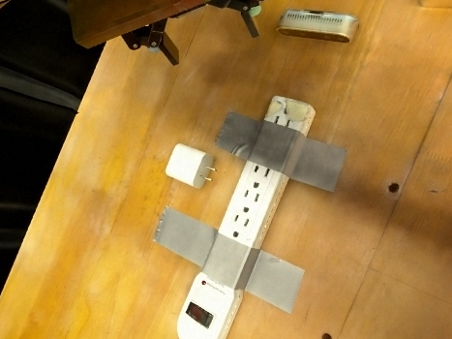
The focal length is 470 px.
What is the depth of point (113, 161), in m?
0.654
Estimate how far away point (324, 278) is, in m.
0.469
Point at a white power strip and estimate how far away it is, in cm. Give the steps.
Location: (258, 203)
Edge pixels: (238, 241), (268, 168)
Apparent size = sqrt((268 - 238)**2 + (241 - 168)**2) = 79 px
Physical size ~ 8.4 cm
Distance from the camera = focal length * physical size / apparent size = 470 * 8.4 / 79 = 50.0 cm
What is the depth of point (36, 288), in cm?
68.3
